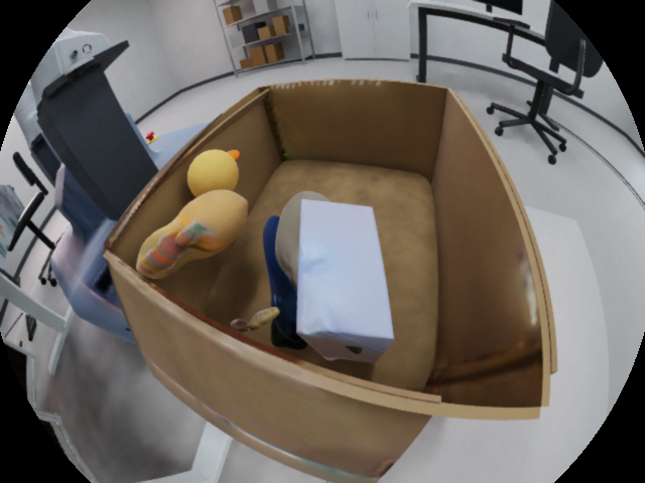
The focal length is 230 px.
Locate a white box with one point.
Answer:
[332, 259]

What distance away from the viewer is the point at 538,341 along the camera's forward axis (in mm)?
83

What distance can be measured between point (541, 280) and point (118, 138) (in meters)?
0.637

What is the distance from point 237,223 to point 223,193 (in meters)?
0.042

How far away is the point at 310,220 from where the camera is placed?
0.195 meters

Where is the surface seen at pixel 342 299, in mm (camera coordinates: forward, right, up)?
(150, 13, -39)

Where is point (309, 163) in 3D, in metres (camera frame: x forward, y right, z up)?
(0.548, -0.031, 0.193)

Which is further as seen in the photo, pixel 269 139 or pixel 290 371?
pixel 269 139

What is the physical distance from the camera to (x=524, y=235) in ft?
0.399

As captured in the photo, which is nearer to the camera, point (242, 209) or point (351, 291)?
point (351, 291)

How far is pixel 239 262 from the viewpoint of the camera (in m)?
0.395

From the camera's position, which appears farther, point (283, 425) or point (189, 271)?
point (189, 271)

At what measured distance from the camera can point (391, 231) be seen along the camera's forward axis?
1.265ft

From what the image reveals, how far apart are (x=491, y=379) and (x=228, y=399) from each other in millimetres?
213

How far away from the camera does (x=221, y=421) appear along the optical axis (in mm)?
183

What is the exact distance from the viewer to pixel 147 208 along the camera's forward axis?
24.4 cm

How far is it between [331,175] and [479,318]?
1.355 ft

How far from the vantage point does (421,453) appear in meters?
0.317
